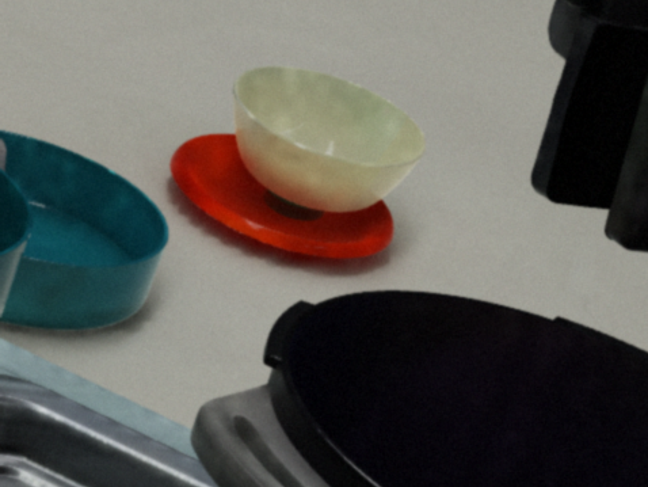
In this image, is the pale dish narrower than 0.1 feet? Nope.
